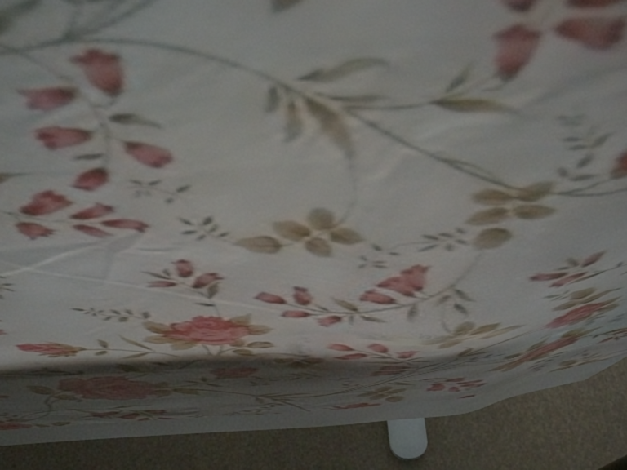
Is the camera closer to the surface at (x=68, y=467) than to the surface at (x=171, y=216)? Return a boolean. false
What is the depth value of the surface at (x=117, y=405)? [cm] 69.0
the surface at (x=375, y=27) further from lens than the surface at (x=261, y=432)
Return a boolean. false
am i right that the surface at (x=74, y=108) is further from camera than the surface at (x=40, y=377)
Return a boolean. false
